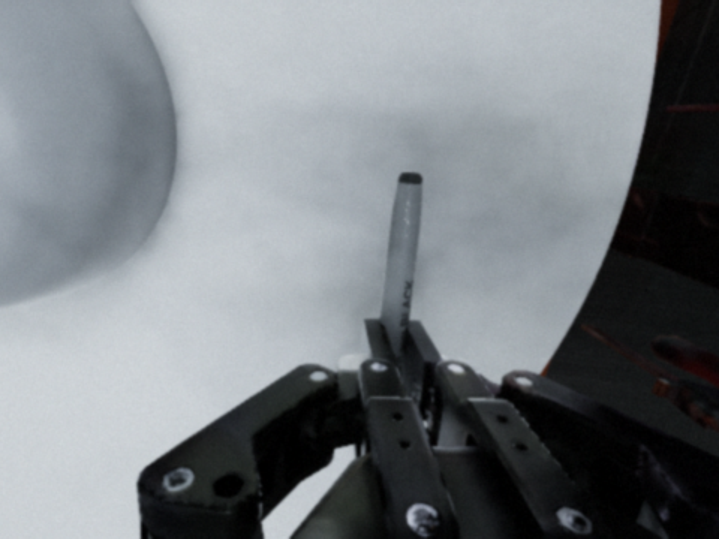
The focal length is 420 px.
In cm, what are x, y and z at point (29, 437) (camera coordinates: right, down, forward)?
(-19.2, 9.8, 23.1)

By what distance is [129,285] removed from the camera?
208 millimetres

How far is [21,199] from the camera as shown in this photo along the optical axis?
0.13 meters

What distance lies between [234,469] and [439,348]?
0.545ft

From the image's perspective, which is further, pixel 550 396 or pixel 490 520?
pixel 550 396

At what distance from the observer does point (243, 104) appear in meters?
0.19

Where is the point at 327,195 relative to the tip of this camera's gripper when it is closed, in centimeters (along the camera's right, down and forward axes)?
(-2.7, -6.5, 2.9)

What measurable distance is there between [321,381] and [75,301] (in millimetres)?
165

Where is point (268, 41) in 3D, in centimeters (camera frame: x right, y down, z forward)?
(-4.0, -9.8, 17.9)

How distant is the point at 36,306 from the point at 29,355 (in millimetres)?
31

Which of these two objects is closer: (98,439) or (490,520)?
(490,520)

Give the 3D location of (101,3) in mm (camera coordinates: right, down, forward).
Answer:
(-95, -97, 147)

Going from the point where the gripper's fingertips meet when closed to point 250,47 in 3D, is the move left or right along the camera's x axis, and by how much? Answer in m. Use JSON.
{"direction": "left", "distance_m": 0.059}

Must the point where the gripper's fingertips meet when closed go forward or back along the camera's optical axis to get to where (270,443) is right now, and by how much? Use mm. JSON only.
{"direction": "back", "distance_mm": 76}

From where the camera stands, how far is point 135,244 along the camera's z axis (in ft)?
0.63

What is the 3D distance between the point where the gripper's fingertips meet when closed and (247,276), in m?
0.08

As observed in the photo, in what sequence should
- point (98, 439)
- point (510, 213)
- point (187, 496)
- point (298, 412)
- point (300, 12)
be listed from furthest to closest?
point (98, 439) → point (510, 213) → point (300, 12) → point (298, 412) → point (187, 496)

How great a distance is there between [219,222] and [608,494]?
0.18 m

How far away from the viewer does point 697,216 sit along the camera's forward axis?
1.515 feet

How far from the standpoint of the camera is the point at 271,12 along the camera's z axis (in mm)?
176

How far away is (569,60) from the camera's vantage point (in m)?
0.19

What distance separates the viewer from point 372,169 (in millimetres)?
200

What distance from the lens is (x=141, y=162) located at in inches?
6.43

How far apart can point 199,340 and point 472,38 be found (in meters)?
0.20

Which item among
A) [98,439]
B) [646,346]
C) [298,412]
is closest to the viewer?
[298,412]
